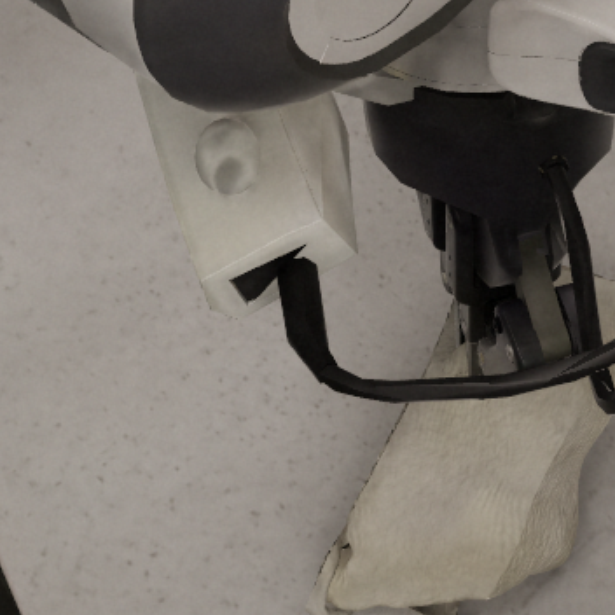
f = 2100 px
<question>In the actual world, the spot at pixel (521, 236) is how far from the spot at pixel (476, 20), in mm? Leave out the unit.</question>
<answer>98</answer>
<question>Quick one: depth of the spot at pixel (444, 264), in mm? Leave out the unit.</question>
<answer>685</answer>
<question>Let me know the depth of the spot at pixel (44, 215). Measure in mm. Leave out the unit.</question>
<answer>905</answer>
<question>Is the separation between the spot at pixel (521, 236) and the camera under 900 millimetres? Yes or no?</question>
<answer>yes</answer>
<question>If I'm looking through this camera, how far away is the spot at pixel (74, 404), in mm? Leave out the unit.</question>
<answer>839</answer>
